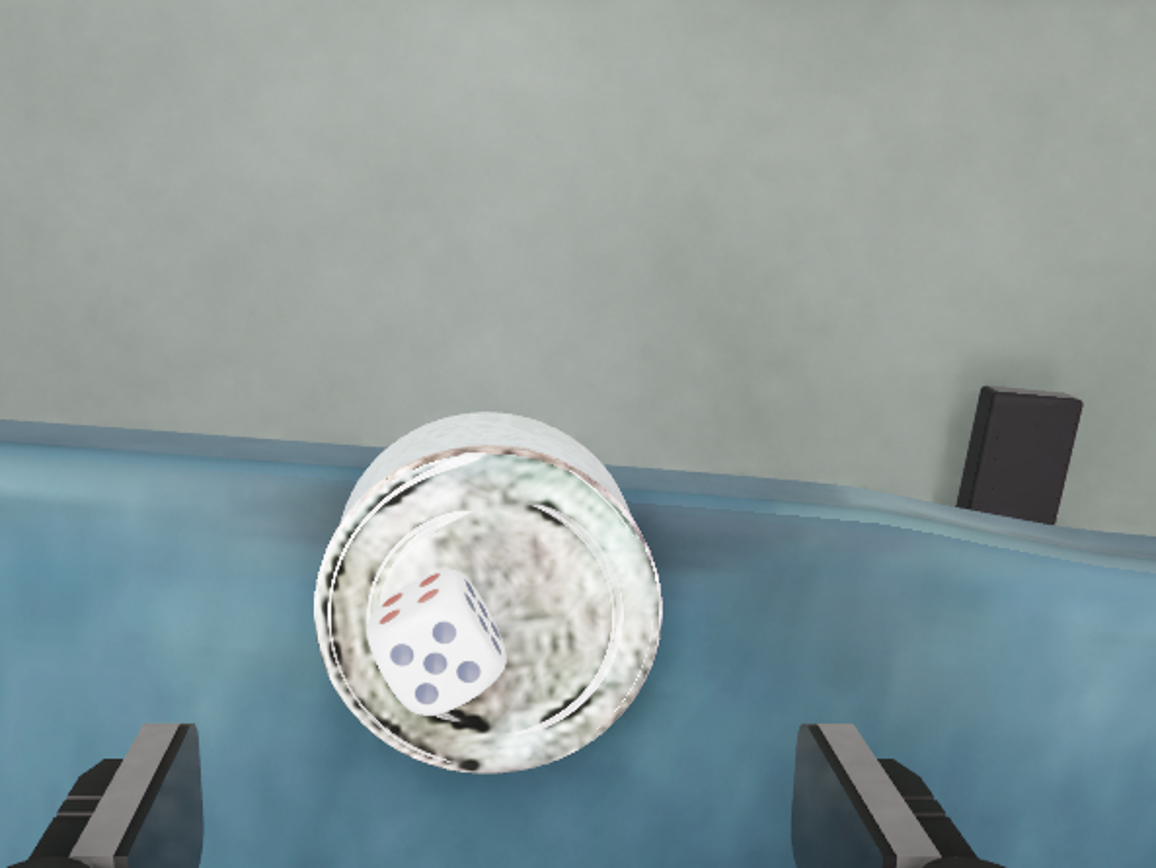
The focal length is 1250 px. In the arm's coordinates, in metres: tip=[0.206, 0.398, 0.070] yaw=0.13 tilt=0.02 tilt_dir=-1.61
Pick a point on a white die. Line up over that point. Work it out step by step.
White die: pixel (443, 629)
Going straight down, the gripper lands at: (493, 671)
Error right in the image ≈ -0.008 m
Error up in the image ≈ 0.015 m
Image right, in the arm's axes = (cos(yaw), sin(yaw)) = (cos(0.13), sin(0.13)) = (0.992, 0.130)
Image up, in the arm's axes = (-sin(yaw), cos(yaw)) = (-0.130, 0.992)
Move = error right * image right + error up * image up = -0.008 * (0.992, 0.130) + 0.015 * (-0.130, 0.992) = (-0.010, 0.014) m
Target = tip + move = (0.206, 0.398) + (-0.010, 0.014) = (0.196, 0.412) m
Length of the move = sqrt((-0.010)^2 + 0.014^2) = 0.017 m
Lined up before moving (within 0.02 m)? 0.017 < 0.02, so yes
